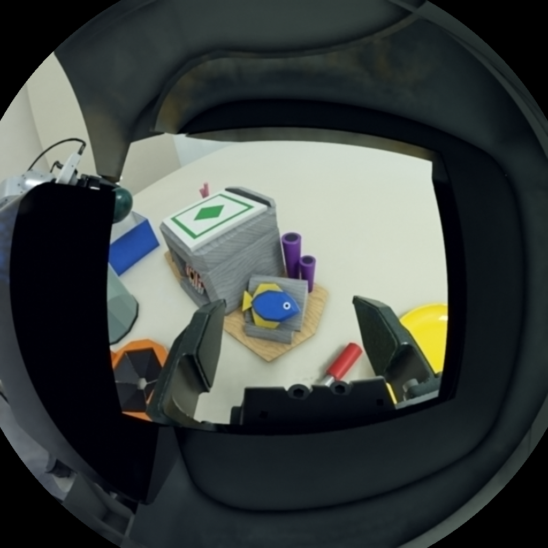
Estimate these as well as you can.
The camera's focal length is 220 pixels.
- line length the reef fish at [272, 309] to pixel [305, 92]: 22 cm
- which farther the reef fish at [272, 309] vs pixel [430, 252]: pixel [430, 252]
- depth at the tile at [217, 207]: 26 cm
